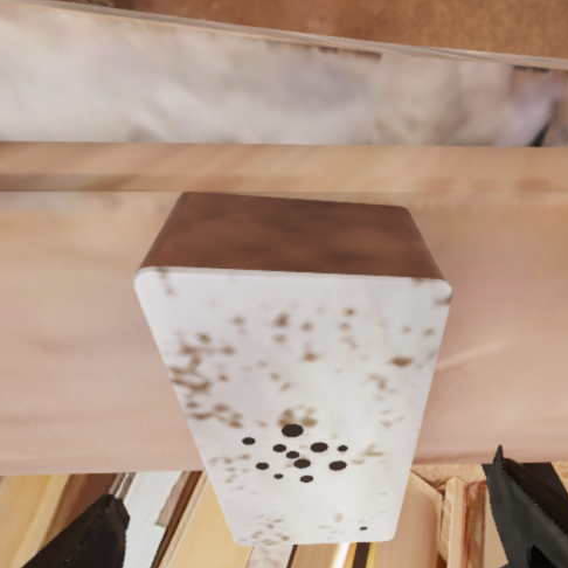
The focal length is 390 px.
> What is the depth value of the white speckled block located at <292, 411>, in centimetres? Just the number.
9.4
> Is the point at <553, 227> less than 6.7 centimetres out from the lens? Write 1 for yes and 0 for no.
0
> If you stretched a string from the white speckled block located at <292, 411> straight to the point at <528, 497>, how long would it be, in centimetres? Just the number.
5.6
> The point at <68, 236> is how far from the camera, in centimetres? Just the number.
11.1
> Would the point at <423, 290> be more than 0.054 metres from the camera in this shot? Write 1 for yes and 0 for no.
1
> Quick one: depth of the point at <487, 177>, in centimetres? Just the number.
10.4
